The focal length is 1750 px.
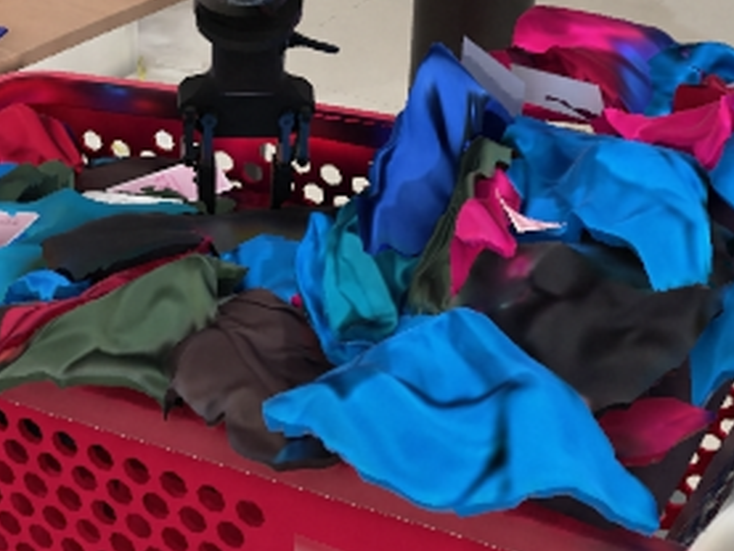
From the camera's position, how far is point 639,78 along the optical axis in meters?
1.25

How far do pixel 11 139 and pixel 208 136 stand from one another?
0.35 m

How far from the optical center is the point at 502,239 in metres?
1.02

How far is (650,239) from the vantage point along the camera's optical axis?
1.02 metres

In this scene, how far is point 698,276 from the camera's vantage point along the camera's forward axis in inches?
39.61

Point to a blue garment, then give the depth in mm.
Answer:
[507, 425], 893 mm

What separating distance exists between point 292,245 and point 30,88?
0.43m

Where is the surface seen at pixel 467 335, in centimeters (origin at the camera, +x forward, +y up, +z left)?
(98.0, -3.4, -5.7)

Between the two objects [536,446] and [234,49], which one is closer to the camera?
[536,446]

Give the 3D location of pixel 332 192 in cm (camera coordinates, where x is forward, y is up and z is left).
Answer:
(146.6, 7.0, 2.9)

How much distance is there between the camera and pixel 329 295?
107.7cm

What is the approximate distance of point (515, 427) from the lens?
2.924ft

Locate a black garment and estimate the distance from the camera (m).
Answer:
[131, 242], 1.159 m

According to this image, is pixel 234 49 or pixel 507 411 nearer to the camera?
pixel 507 411

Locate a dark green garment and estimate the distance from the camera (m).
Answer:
(125, 319), 1.056 m

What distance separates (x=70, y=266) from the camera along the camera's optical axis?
3.761 feet

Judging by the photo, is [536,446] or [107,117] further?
[107,117]

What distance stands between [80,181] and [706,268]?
656mm

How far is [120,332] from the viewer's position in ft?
3.44

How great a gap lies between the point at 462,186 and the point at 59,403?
28.5 cm
